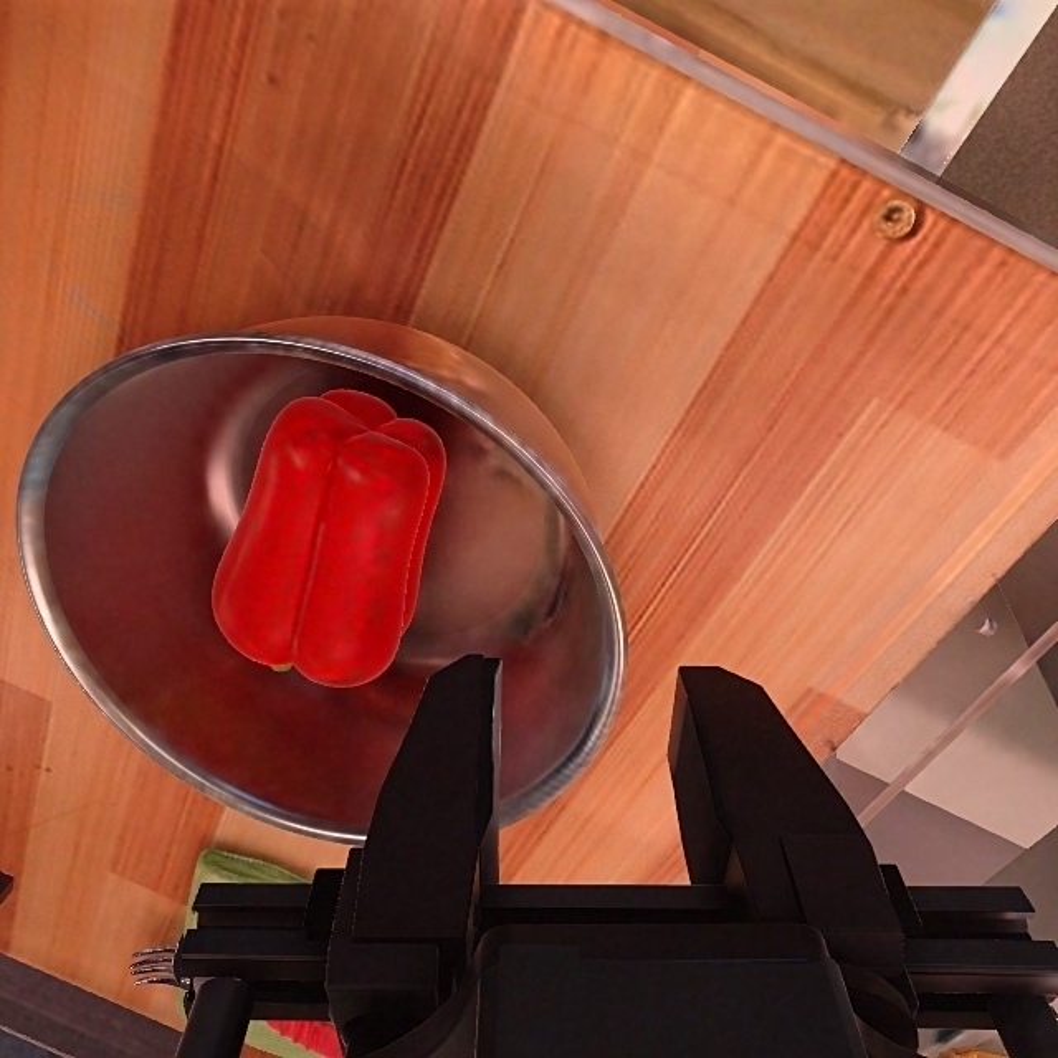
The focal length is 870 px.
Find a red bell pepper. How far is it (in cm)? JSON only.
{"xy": [351, 490], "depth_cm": 16.1}
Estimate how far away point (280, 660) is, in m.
0.178
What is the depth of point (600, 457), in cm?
18.8
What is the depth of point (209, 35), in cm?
15.9
